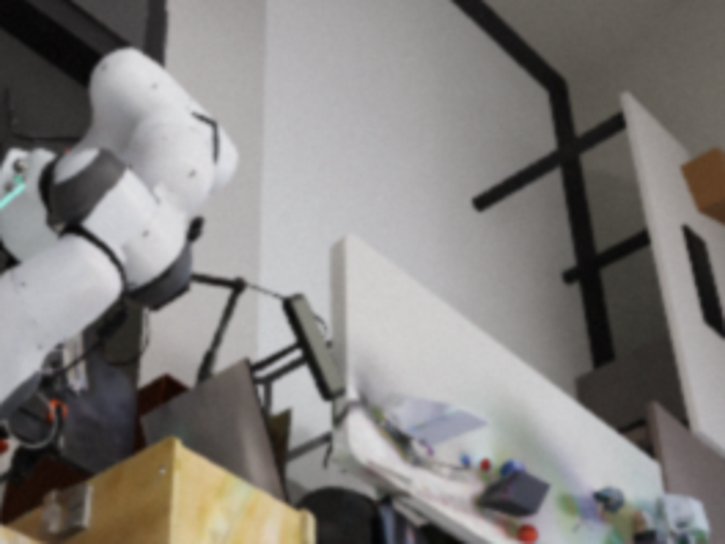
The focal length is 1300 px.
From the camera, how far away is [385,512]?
2.565 m

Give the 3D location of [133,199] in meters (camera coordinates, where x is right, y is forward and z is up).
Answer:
(-0.281, 1.576, 0.090)

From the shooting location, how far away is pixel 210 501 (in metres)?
1.752

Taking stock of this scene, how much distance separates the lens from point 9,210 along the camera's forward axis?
199.6cm

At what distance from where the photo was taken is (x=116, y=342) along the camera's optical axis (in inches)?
86.55

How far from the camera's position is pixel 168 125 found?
170.4 centimetres

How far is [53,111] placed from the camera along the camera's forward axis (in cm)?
236.1

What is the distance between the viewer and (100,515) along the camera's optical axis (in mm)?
1760

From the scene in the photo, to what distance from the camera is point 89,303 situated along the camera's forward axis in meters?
1.521

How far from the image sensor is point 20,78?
233.1 cm
